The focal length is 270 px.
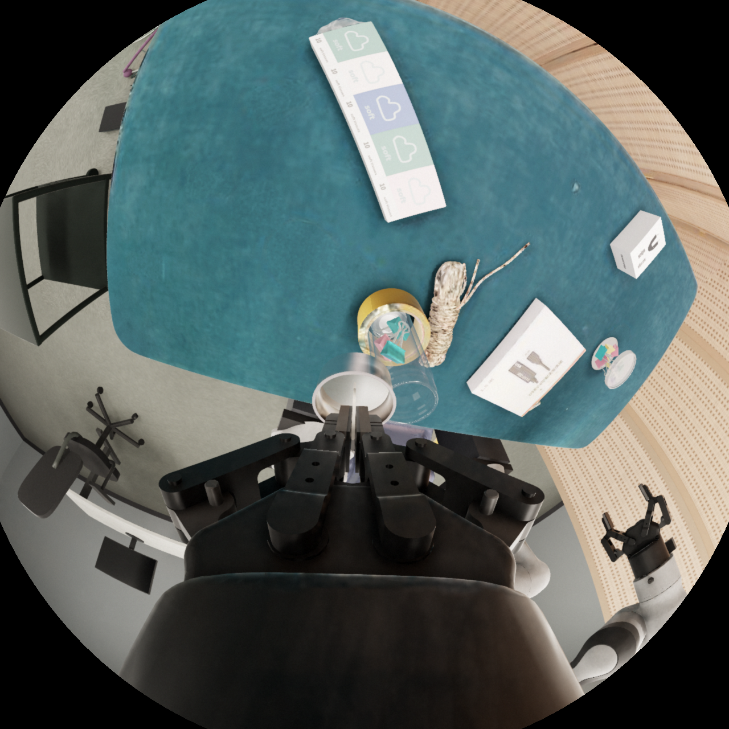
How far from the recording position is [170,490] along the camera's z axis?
6.2cm

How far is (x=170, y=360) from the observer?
1.444 feet

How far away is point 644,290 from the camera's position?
374 millimetres

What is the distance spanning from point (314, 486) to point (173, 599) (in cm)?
5.1

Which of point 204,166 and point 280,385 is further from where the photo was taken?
point 280,385

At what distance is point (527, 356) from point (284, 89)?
55.9 cm

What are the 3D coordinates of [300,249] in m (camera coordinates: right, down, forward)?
(-0.088, -0.158, 0.345)

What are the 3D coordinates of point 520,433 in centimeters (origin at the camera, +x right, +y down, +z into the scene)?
(40.6, 18.0, 61.8)

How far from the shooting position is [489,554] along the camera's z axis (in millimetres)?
50

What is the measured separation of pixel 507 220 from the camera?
0.322 m

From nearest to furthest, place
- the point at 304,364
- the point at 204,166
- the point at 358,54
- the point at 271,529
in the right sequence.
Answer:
the point at 271,529, the point at 358,54, the point at 204,166, the point at 304,364

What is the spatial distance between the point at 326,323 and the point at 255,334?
0.394ft

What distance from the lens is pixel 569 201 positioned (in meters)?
0.293

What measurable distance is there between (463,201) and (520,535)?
379 mm

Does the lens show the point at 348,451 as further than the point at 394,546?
Yes

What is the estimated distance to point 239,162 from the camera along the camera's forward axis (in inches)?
10.37

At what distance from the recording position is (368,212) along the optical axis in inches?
12.61
